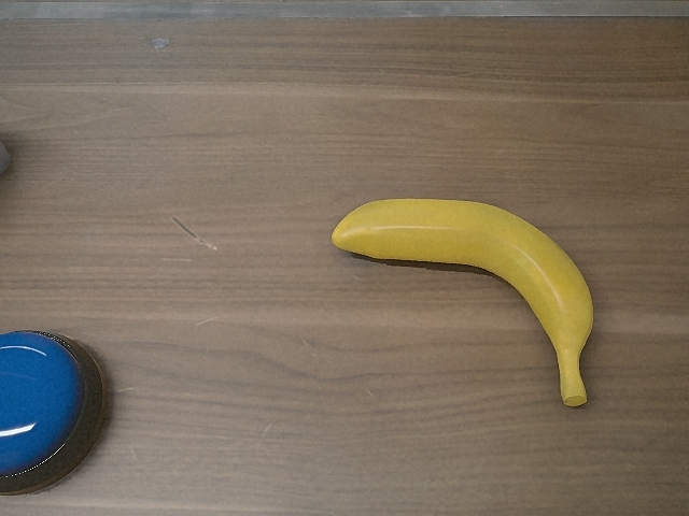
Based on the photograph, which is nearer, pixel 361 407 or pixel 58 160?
pixel 361 407

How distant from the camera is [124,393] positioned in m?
0.391

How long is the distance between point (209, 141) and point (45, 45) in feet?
0.517

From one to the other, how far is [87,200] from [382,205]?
0.195 meters

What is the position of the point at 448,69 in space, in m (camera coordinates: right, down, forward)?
(0.076, -0.138, 0.506)

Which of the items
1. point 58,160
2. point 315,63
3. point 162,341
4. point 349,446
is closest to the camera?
point 349,446

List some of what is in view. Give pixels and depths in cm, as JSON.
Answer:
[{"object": "toy banana", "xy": [486, 229], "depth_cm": 39.7}]

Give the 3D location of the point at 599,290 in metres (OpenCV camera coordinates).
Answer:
(0.155, 0.020, 0.422)

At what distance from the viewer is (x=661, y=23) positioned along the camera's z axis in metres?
0.529

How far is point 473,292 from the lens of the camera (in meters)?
0.421

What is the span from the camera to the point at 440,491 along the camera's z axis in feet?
1.200

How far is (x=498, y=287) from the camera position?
16.63 inches

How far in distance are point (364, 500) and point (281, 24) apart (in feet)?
1.154

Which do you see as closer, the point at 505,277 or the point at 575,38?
the point at 505,277

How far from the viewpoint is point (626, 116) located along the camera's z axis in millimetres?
486

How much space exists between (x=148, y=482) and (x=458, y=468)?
6.51 inches

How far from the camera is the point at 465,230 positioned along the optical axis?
0.396m

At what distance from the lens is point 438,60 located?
0.510 meters
